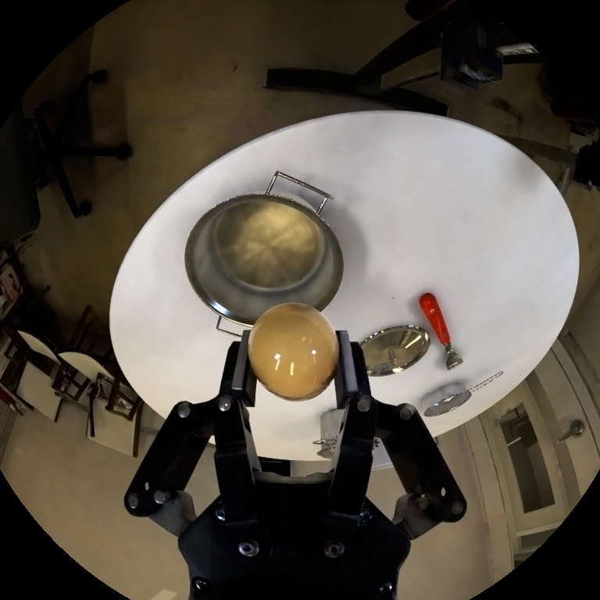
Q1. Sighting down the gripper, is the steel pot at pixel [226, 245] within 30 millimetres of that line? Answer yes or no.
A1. No.

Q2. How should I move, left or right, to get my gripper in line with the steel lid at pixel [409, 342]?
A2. Right.

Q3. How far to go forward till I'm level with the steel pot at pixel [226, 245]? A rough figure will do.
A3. 7 centimetres.

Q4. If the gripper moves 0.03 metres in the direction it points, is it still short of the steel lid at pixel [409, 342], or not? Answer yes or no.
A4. Yes.

